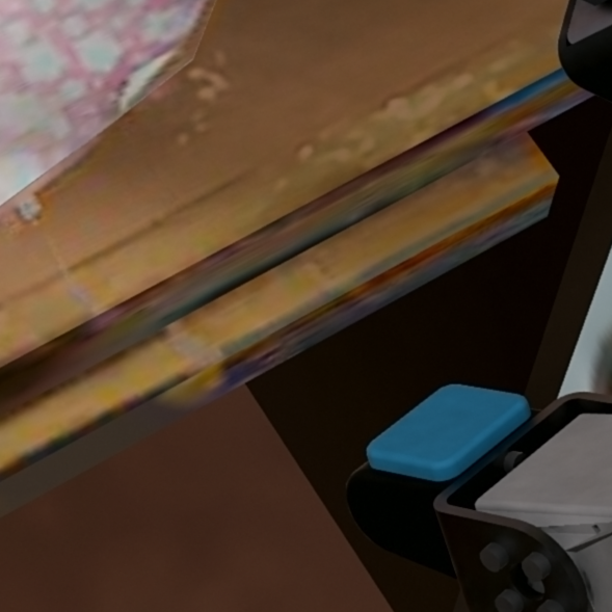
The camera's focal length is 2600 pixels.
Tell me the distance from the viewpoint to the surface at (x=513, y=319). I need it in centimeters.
Around 86 centimeters
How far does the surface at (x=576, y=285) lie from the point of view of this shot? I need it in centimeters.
Around 82 centimeters
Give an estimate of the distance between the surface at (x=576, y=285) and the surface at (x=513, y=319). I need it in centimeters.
Around 5 centimeters
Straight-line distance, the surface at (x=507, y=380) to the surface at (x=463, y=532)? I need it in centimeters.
Around 52 centimeters
